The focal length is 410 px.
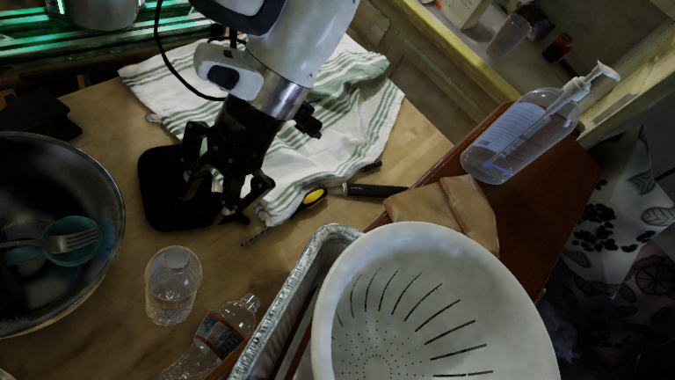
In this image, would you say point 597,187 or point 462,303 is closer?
point 462,303

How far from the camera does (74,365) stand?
0.532 metres

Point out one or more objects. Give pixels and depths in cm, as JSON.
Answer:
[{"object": "clear pump bottle", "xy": [518, 140], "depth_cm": 65.7}, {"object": "white colander", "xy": [397, 341], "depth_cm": 52.5}, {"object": "red jar", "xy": [565, 45], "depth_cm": 141.2}, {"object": "water bottle", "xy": [172, 297], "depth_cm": 47.5}, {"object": "foil tray", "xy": [298, 287], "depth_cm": 46.8}]

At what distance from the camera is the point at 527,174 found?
82.0cm

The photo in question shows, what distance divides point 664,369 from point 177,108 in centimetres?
197.7

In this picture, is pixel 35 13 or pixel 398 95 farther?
pixel 398 95

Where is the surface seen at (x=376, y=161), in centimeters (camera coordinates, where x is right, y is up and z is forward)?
(8.5, 6.2, 88.8)

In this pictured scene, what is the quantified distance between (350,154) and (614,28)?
1.212m

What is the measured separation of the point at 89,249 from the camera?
589 millimetres

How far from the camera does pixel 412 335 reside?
52.9cm

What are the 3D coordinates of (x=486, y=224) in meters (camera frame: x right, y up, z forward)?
(0.255, -0.060, 0.702)

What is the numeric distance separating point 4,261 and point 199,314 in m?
0.256

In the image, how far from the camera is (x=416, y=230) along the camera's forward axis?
17.32 inches

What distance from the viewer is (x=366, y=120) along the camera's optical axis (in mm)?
955

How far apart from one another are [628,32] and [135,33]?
1565mm

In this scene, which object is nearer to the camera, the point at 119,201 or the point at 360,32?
the point at 119,201

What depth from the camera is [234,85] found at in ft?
1.439

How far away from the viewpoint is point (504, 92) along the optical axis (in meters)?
1.240
